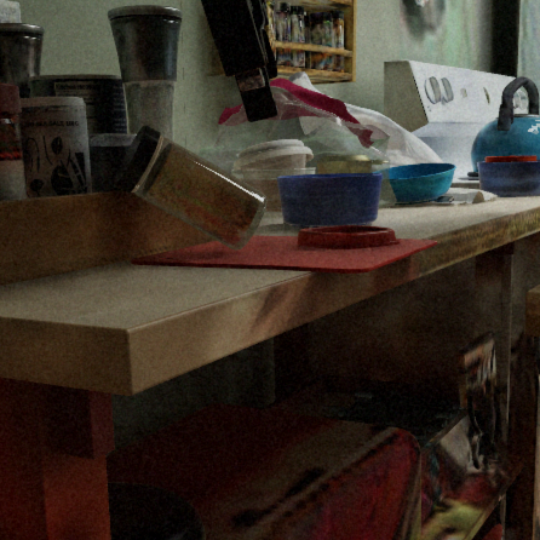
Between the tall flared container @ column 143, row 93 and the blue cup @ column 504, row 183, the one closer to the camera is the tall flared container.
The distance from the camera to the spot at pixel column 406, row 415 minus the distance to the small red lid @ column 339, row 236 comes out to 2 ft.
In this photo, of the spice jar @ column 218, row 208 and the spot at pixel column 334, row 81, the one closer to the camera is the spice jar @ column 218, row 208.
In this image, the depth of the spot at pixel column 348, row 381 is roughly 5 ft.
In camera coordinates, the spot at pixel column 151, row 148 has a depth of 2 ft.
